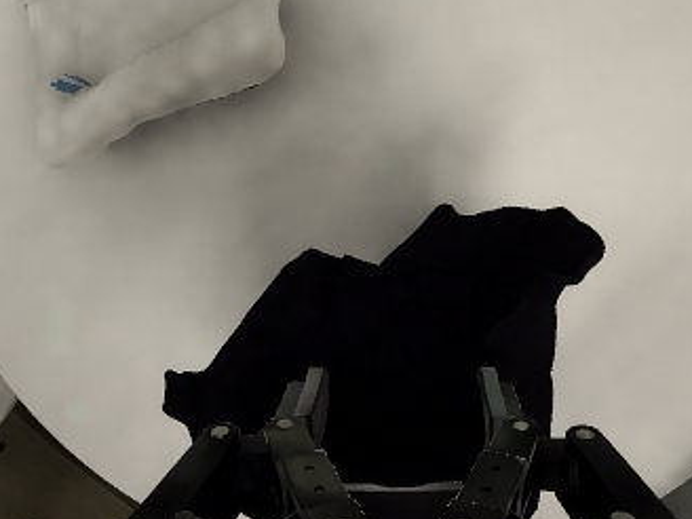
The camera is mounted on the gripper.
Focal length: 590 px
Question: What distance separates the spot at pixel x=397, y=138 from the camera (centimeters)?
Answer: 41.2 cm.

Question: Guess how far the spot at pixel x=484, y=3 is from the lens. Give it in centimeters.
Answer: 37.8 cm.

Question: what is distance between the spot at pixel x=389, y=264 and the spot at pixel x=397, y=138
Give it in centimeters.
Answer: 9.3 cm.

Question: What's the distance to the spot at pixel x=91, y=5 from the camera position (centimeters)?
Answer: 34.5 cm.

Question: Could you check if the spot at pixel x=627, y=306 is closer to the camera than 90 cm? (yes/no)
Answer: Yes.

Question: Please tell me the depth of the spot at pixel x=526, y=290 as seen from the camera. Give it in centimeters.
Answer: 23.5 cm.

Question: Where along the depth axis is the spot at pixel x=104, y=100, counting from the camera (centimeters)?
Answer: 35.4 cm.

Question: Please determine how far apart the spot at pixel x=104, y=100 and the spot at pixel x=484, y=3 are. Give it in centimeters.
Answer: 26.6 cm.

